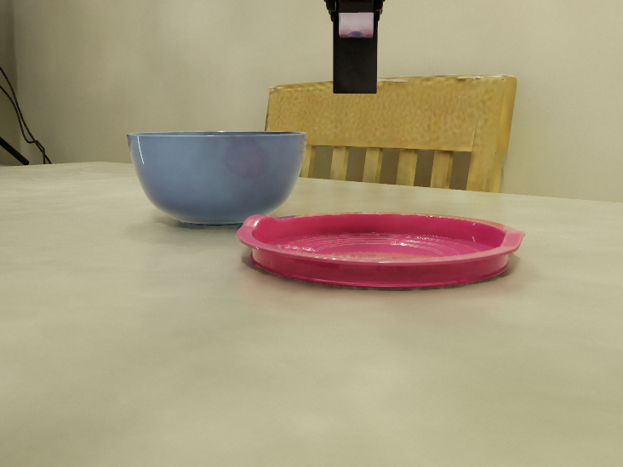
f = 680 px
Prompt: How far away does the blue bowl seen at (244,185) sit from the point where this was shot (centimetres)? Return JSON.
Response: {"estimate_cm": 51.4}

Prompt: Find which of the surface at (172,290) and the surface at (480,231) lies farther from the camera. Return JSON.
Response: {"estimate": "surface at (480,231)"}

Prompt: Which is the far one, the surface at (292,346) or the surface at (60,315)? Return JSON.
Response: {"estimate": "surface at (60,315)"}

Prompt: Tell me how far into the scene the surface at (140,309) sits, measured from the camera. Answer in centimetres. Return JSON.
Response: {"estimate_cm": 31.3}

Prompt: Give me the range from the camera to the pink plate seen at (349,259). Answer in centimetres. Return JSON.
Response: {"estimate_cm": 33.8}

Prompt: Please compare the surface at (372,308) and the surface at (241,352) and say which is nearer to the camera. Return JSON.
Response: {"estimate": "surface at (241,352)"}

